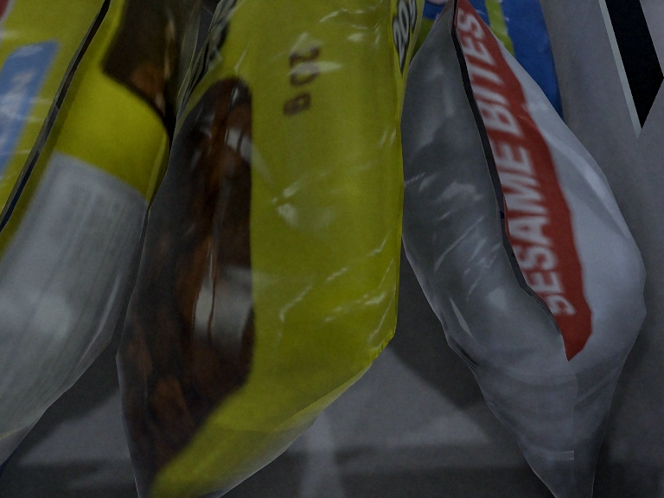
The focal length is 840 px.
please estimate depth for the spot at <106, 354>
A rough figure will do.
21 centimeters.
please estimate depth for the spot at <63, 150>
A rough figure will do.
11 centimeters.
please estimate depth for the spot at <327, 469>
A rough figure will do.
19 centimeters.
please estimate depth for the spot at <544, 250>
A rough figure will do.
13 centimeters.
please estimate depth for the spot at <322, 60>
A rough figure will do.
13 centimeters.
please estimate depth for the spot at <194, 242>
A rough figure will do.
13 centimeters.
